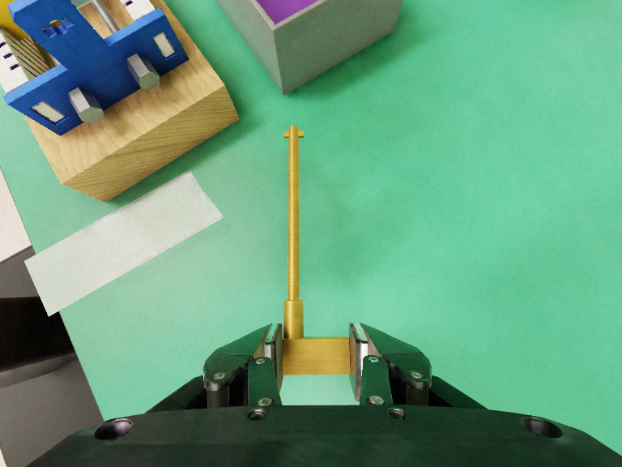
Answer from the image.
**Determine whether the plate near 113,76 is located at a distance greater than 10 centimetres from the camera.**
yes

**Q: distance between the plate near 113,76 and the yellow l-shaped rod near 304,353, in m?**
Looks like 0.201 metres.

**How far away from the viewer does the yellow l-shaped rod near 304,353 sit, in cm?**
Somewhere near 13.5 centimetres.

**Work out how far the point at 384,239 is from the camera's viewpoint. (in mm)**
215 millimetres from the camera.

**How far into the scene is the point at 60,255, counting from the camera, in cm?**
Maybe 21.6 centimetres.

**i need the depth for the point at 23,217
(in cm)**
Roughly 22.2 centimetres from the viewpoint.

